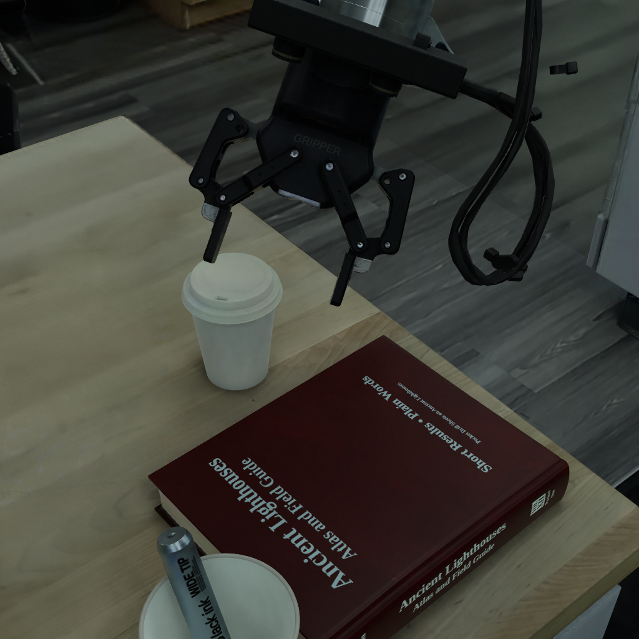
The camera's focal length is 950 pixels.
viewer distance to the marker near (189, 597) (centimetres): 53.3
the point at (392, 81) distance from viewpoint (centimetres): 57.3
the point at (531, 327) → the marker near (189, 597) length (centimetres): 180.2
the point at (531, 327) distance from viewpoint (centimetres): 223.7
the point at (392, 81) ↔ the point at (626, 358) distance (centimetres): 173.0
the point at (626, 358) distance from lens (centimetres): 215.8
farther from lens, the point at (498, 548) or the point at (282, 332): point at (282, 332)
